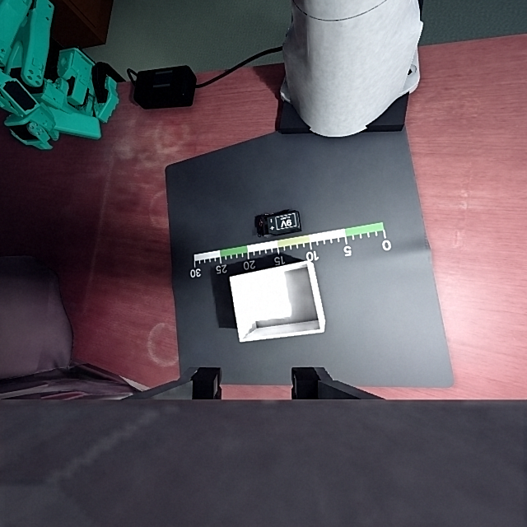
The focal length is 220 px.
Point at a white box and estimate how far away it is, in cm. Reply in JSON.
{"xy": [294, 296], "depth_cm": 33.4}
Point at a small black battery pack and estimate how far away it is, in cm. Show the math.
Pixel: (279, 222)
Edges: (277, 215), (280, 235)
Span in pixels = √((280 − 277)² + (235 − 215)²) = 20 px
Physical span ≈ 3.1 cm
Depth = focal length × physical span / span in pixels = 220 × 3.1 / 20 = 34.1 cm
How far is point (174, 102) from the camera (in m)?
0.406
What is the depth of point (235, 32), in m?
1.279
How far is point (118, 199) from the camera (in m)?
0.454
